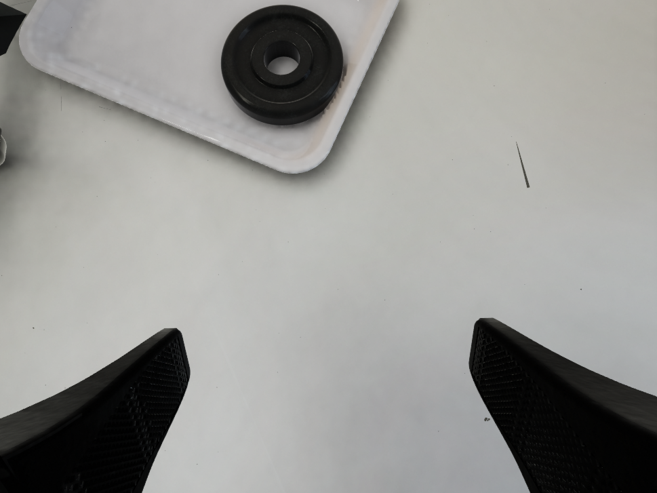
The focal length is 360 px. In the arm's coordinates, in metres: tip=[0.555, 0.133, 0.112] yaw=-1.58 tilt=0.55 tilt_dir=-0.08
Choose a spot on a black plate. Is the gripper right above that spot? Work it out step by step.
Black plate: pixel (285, 40)
Where the gripper would land: (320, 333)
Error right in the image ≈ -0.018 m
Error up in the image ≈ 0.223 m
Image right, in the arm's axes = (cos(yaw), sin(yaw)) = (cos(-1.58), sin(-1.58)) = (-0.009, -1.000)
Image up, in the arm's axes = (-sin(yaw), cos(yaw)) = (1.000, -0.009)
Move = error right × image right + error up × image up = -0.018 × (-0.009, -1.000) + 0.223 × (1.000, -0.009) = (0.223, 0.016) m
Target = tip + move = (0.555, 0.133) + (0.223, 0.016) = (0.778, 0.149) m
Distance to move = √(0.223² + 0.016²) = 0.224 m
Lined up (within 0.02 m)? 0.224 ≥ 0.02, so no
